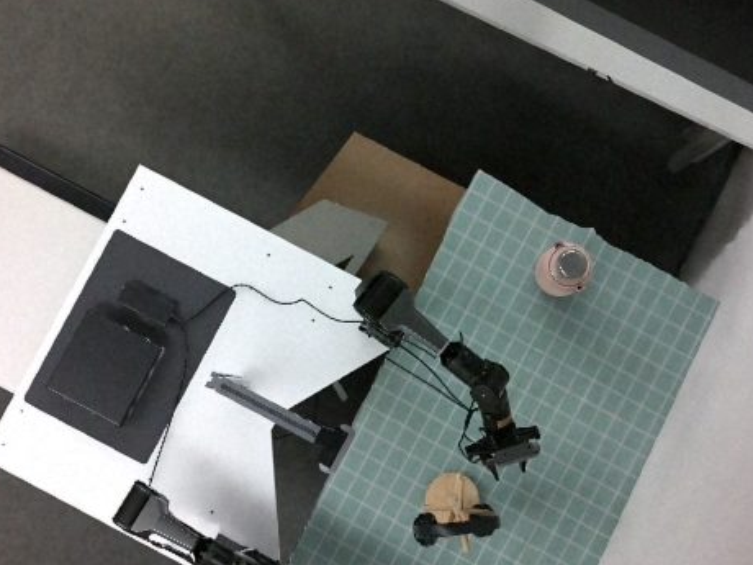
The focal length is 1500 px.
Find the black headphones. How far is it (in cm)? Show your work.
Position in the image: (482, 524)
Edge pixels: (412, 529), (494, 529)
Size in pixels = 494 - 412 = 82 px
Actual size: about 16.5 cm
Depth = focal length * actual size / size in pixels = 1500 * 16.5 / 82 = 301.8 cm
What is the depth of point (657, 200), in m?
4.034
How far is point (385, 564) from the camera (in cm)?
322.9
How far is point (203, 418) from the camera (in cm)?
318.8
